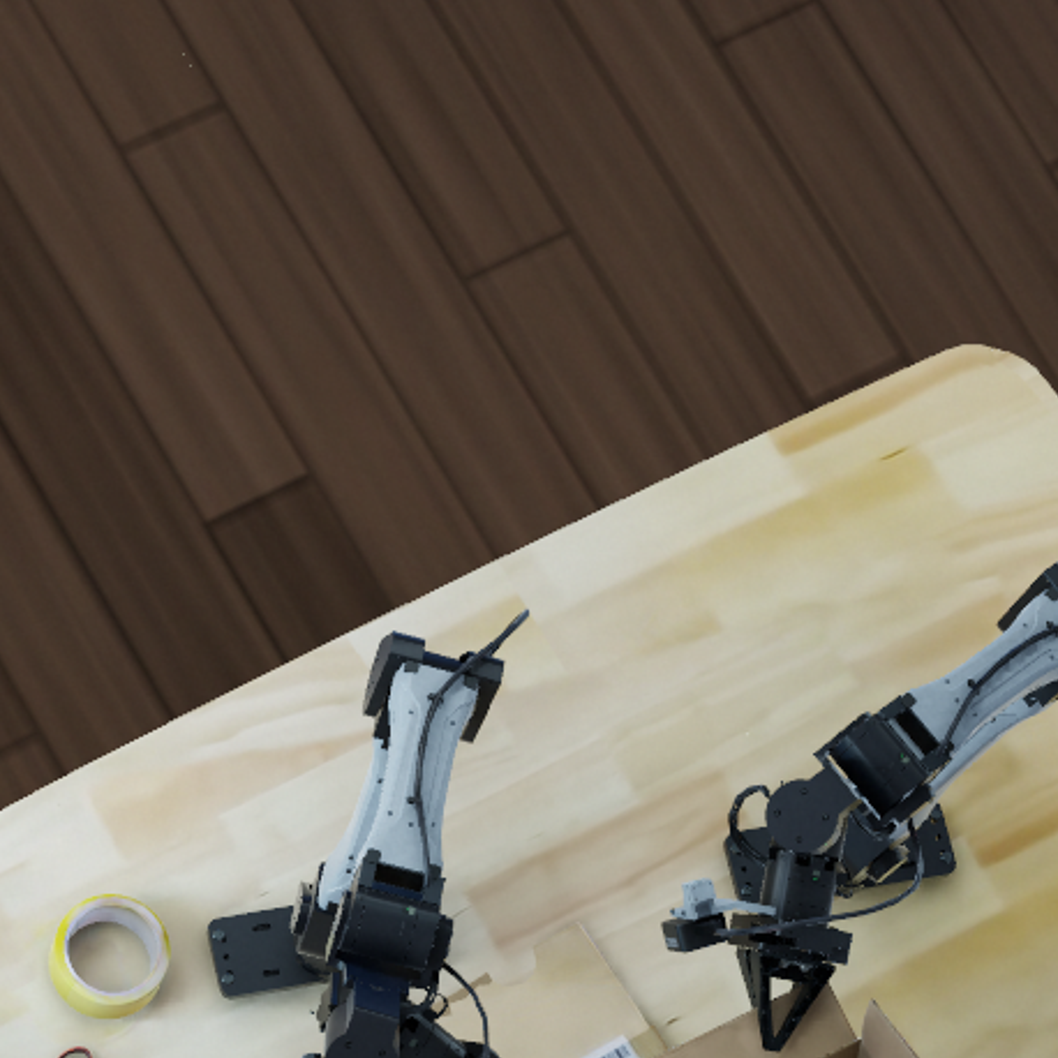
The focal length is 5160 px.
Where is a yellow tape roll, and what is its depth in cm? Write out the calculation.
Location: (105, 911)
Opposite edges: (81, 1012), (136, 900)
Size in the image = sqrt((136 - 81)**2 + (1012 - 900)**2) = 125 px
Real size ~ 10.4 cm
Distance = focal length * real size / size in the image = 5160 * 10.4 / 125 = 429.3 cm
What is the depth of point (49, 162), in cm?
538.5
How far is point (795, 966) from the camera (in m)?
4.065
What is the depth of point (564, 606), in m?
4.527
